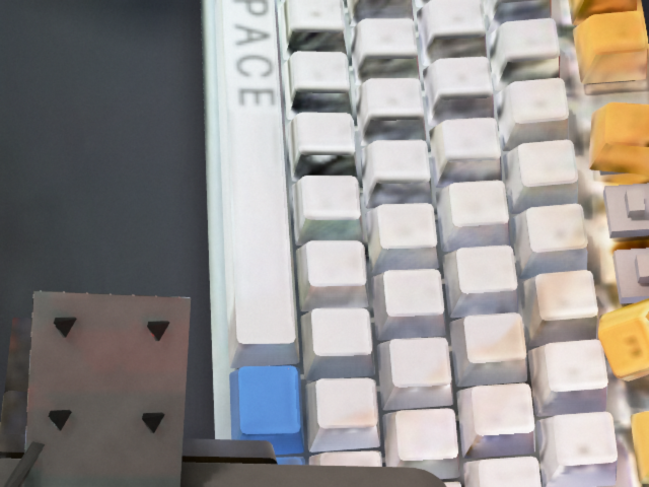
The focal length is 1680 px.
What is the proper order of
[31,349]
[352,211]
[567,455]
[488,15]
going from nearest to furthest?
[31,349] < [567,455] < [352,211] < [488,15]

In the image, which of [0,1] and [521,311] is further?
[0,1]

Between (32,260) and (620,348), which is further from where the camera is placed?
(32,260)

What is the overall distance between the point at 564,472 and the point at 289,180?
106 mm

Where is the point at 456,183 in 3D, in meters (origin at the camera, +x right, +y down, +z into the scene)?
(0.033, -0.015, 0.420)

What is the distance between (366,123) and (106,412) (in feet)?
0.526

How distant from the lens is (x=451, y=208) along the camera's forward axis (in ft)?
1.368

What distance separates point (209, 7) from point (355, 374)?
11.7 centimetres

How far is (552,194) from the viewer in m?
0.420

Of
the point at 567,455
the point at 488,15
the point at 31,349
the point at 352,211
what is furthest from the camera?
the point at 488,15

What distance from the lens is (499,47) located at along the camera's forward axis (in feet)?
1.440

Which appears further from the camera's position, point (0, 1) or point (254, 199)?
point (0, 1)

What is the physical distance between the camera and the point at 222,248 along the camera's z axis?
42.9 cm

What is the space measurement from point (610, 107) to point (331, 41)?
0.075 meters

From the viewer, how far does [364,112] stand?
1.421ft

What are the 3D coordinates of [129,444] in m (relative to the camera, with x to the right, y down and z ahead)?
(-0.034, 0.035, 0.291)

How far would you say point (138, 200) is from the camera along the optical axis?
447mm

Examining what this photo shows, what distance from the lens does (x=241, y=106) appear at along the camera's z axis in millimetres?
431

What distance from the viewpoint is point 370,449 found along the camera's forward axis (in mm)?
405

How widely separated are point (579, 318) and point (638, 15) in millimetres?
87

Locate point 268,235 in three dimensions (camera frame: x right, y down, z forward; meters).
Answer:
(-0.014, -0.002, 0.416)

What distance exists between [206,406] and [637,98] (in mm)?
139

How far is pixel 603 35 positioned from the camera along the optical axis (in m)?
0.435
